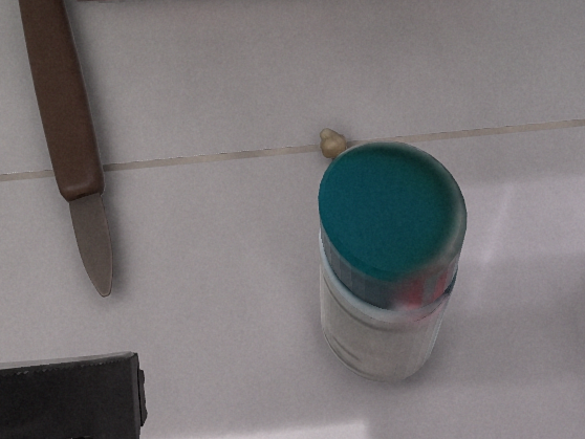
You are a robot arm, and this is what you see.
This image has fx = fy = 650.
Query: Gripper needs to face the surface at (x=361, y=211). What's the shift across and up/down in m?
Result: In the wrist camera view, aligning the jaws with the surface at (x=361, y=211) takes a move of 0.003 m to the left and 0.020 m up.
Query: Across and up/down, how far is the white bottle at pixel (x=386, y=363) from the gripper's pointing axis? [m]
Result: Aligning the claw with the white bottle at pixel (x=386, y=363) in the end effector's frame takes 0.002 m to the right and 0.034 m down.
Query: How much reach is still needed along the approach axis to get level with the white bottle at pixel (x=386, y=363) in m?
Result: Measured along the approach axis, the fingertips are short of the white bottle at pixel (x=386, y=363) by 0.081 m.
